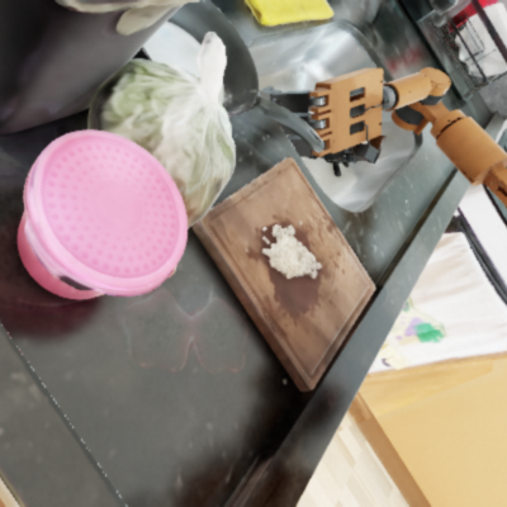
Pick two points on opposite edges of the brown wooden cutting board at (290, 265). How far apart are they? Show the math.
True size ≈ 23.8 cm
Edges: (239, 189), (342, 343)
Size in the image = √((342 - 239)² + (343 - 189)²) = 185 px
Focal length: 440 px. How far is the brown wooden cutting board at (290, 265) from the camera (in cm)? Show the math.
Distance from the camera = focal length × true size / size in the image = 440 × 23.8 / 185 = 56.6 cm
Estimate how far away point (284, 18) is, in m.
0.816
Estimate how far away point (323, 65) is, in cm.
114.3
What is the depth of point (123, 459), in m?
0.367
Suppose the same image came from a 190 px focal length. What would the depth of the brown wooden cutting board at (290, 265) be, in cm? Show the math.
Distance from the camera = focal length × true size / size in the image = 190 × 23.8 / 185 = 24.4 cm
